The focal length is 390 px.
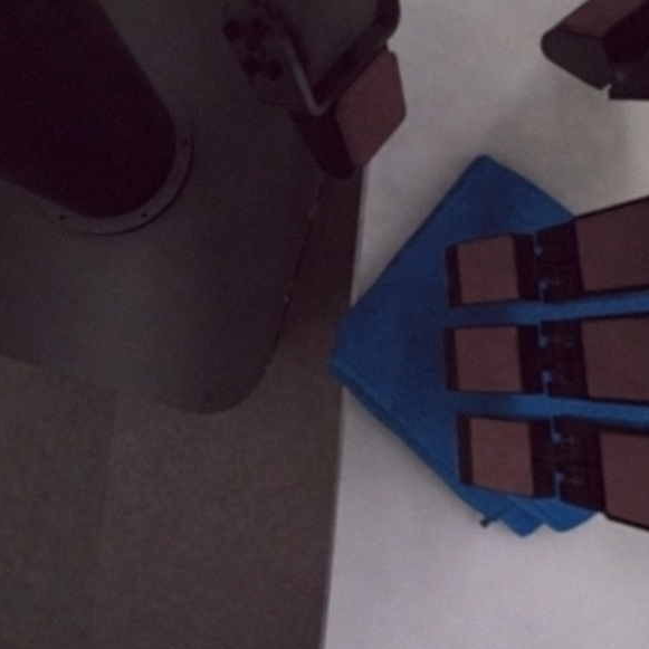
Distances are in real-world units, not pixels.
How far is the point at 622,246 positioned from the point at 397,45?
17.7 centimetres

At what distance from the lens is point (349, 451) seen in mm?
227

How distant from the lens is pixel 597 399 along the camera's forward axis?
13.6cm

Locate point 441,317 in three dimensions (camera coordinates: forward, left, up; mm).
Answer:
(205, -56, 5)

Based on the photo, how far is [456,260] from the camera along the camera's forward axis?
0.527ft

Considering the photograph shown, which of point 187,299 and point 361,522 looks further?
point 187,299

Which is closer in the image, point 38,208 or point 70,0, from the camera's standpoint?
point 70,0

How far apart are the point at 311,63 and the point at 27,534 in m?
1.099

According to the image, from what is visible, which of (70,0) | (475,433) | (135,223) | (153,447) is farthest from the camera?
(153,447)

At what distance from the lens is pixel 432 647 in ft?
0.764

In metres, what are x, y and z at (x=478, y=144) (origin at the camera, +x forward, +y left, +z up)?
(0.228, -0.084, 0.105)

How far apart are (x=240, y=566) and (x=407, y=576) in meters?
0.751

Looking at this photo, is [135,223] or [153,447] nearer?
[135,223]

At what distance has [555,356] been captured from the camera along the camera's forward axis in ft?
0.497

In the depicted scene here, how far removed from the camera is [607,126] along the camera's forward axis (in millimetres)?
234

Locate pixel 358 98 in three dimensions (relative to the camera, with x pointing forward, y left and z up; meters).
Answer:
(0.092, -0.007, 0.055)

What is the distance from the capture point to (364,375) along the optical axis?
20.0cm

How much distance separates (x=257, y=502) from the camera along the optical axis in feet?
2.753

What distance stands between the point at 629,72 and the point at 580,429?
13.2 cm

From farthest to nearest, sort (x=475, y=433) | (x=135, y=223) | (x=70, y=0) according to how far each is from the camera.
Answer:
(x=135, y=223), (x=70, y=0), (x=475, y=433)

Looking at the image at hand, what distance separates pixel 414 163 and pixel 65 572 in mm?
1058

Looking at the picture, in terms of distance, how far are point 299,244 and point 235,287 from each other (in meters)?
0.089

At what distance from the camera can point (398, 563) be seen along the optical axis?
0.230 m
